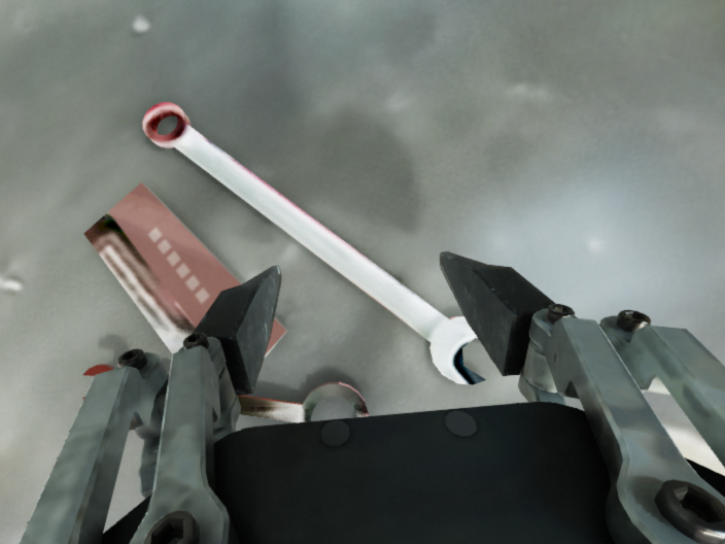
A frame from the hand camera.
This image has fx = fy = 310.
Question: Quick check: how far is the large silver combination wrench at column 203, row 154 from point column 236, row 310 (cm)?
Answer: 11.4 cm

Question: Quick check: how far is point column 235, row 439 from point column 243, row 379 (cm)?
Answer: 3.6 cm

Question: Quick check: how far is point column 257, row 204 from point column 157, row 109 (cm)?
Answer: 7.9 cm

Question: Quick check: how far is point column 541, row 427 from point column 328, row 480 (cm)?
Answer: 3.3 cm

Question: Camera-wise, point column 328, row 480 or the large silver combination wrench at column 203, row 154, which is closer?
Answer: Point column 328, row 480

